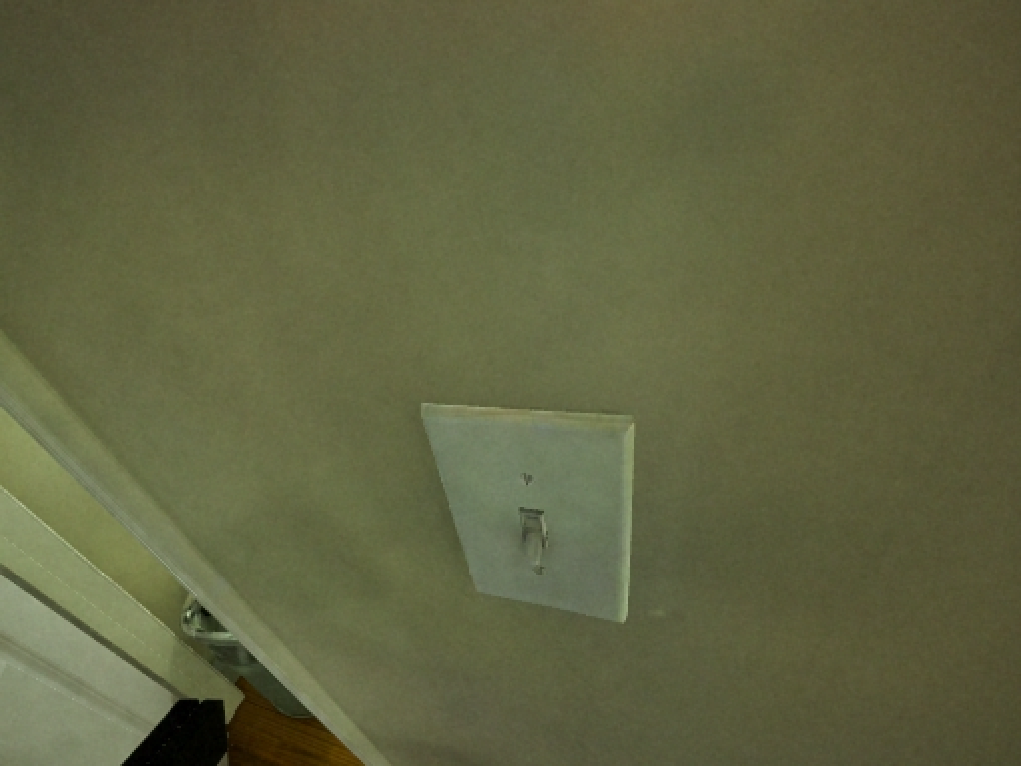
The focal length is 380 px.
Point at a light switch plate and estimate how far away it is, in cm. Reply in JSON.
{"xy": [487, 445], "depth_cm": 14.4}
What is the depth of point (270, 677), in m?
1.13
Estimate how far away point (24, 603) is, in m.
0.77
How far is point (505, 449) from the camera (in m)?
0.14
